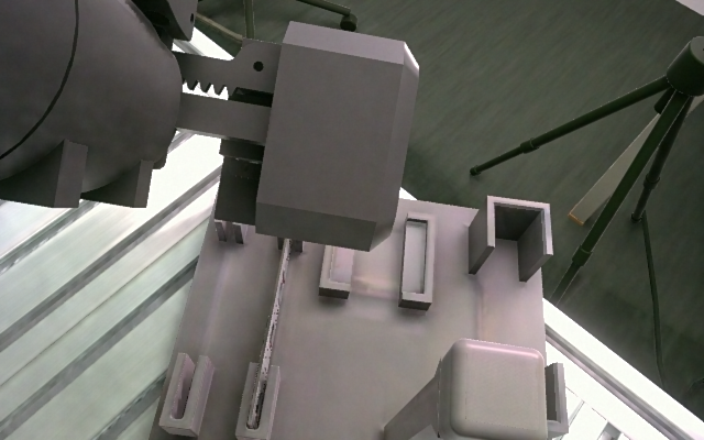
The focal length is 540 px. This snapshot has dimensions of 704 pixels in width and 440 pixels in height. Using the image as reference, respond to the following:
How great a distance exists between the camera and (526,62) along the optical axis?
5.327 feet

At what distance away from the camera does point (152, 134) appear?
0.454 feet

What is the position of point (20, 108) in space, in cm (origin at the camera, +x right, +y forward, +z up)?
(-5.1, 8.3, 1.7)

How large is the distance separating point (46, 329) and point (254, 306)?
4.51 inches

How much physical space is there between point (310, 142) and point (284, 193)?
0.051ft

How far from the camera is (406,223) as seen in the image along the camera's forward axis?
1.109 ft

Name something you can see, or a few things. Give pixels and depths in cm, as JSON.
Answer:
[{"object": "tripod", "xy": [686, 77], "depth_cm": 82.5}]

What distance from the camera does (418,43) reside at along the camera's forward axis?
5.313ft

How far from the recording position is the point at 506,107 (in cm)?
152.9

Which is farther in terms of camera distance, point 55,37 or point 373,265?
point 373,265

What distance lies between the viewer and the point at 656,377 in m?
1.189

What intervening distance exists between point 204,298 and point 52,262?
95mm

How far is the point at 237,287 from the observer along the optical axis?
12.46 inches

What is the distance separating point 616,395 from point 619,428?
0.026m

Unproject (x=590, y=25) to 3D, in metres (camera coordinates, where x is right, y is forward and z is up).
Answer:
(0.756, 1.729, 0.616)

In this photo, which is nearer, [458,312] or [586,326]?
[458,312]

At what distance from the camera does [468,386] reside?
161 mm

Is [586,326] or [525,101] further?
[525,101]
